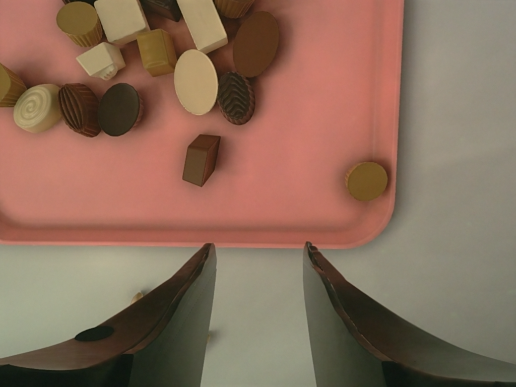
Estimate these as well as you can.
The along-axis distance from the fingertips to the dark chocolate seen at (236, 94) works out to 11.1 cm.
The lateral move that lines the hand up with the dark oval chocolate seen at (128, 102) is 9.0 cm left.
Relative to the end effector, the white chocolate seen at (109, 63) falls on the left.
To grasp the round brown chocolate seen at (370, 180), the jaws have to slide right.
